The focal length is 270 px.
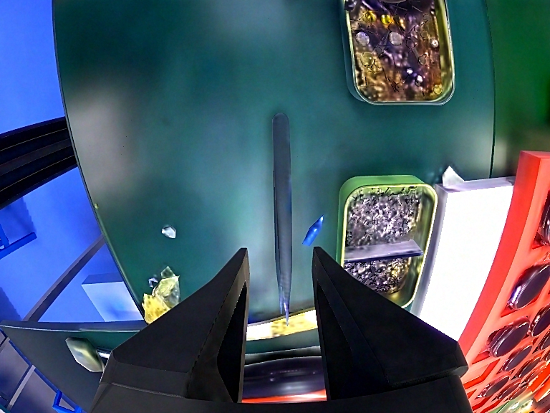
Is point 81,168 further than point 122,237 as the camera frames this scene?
No

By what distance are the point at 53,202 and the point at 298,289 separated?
51.17 inches

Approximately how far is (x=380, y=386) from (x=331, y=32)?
145 millimetres

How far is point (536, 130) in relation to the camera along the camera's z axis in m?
0.132

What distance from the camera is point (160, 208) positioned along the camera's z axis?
159 mm

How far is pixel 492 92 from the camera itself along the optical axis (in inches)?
4.92

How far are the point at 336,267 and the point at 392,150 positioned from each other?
0.089 m

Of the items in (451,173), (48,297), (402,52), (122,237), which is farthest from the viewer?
(48,297)

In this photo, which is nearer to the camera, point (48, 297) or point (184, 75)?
point (184, 75)

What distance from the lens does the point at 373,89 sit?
124 millimetres

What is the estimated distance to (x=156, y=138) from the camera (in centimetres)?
14.2

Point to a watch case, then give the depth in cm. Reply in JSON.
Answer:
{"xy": [497, 347], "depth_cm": 16.8}

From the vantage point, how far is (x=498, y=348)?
0.550ft

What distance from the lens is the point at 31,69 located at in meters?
0.720

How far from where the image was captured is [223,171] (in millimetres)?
150

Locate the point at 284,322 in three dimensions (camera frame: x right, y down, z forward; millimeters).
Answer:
(7, 87, 192)

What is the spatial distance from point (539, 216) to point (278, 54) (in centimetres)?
19.4

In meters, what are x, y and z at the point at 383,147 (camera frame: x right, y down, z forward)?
(0.061, -0.033, 0.143)

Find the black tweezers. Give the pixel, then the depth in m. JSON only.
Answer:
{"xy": [279, 193], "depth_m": 0.149}
